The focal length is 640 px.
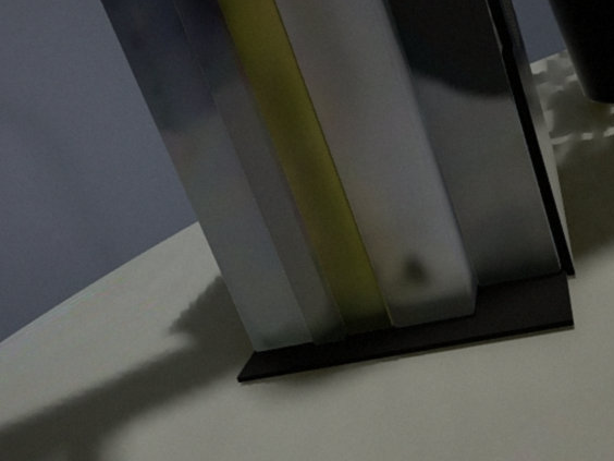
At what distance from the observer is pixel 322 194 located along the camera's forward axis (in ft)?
0.530

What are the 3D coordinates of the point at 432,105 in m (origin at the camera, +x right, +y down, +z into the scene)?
(0.031, -0.031, 0.157)

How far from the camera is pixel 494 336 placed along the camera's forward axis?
0.496ft

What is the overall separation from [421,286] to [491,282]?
0.073 ft

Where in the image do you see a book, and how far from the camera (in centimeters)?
(285, 117), 15.6 centimeters

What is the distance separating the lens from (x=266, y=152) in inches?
6.28

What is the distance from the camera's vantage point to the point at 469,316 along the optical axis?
0.162 m

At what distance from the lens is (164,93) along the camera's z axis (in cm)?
16.4

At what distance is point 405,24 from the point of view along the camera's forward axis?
15.2cm

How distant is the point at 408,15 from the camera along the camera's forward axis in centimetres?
15.1

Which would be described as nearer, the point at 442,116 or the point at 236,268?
the point at 442,116

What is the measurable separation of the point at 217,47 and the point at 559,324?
0.102 m

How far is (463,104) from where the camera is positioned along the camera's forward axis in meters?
0.155

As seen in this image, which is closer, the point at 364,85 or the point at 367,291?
the point at 364,85

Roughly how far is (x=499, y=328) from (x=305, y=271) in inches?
2.00

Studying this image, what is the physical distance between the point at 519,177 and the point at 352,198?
0.042 m

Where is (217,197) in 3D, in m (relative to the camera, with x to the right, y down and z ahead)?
(-0.024, -0.009, 0.171)

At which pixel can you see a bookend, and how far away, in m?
[536,138], 0.155 m
